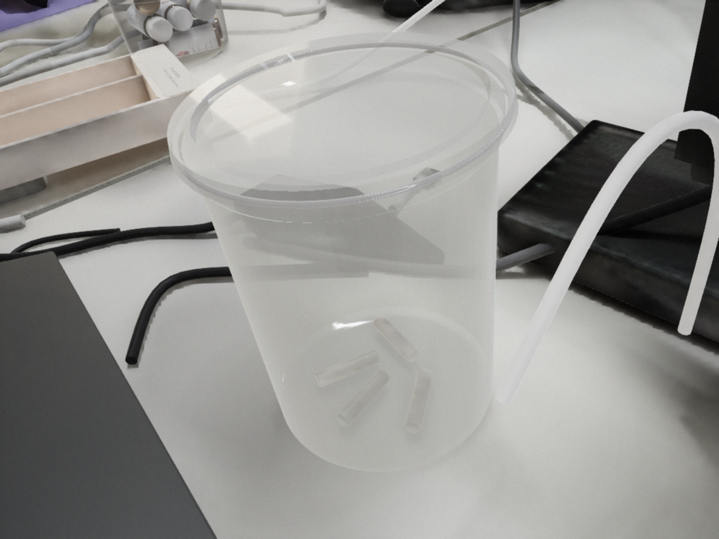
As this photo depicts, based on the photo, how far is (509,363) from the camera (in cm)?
29.3

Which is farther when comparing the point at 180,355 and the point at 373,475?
the point at 180,355

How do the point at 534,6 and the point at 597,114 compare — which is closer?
the point at 597,114

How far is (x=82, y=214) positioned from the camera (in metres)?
0.44

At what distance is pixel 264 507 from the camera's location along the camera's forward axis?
0.25 meters

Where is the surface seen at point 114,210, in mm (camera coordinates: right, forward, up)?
(-167, 443, 40)

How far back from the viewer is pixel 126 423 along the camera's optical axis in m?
0.24

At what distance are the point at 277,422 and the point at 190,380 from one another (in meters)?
0.05

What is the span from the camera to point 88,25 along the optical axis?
2.337ft

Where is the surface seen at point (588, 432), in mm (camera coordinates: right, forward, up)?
(92, 261, -65)

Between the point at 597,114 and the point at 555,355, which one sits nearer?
the point at 555,355

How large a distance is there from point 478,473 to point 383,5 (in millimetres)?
538

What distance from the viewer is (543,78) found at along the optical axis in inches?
20.12

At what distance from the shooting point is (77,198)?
1.543 ft

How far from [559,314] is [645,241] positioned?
0.05 metres

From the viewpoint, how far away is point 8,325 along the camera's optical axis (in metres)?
0.29

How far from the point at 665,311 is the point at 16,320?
292 mm

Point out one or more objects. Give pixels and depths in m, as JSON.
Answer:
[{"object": "white cable", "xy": [27, 60], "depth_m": 0.698}]
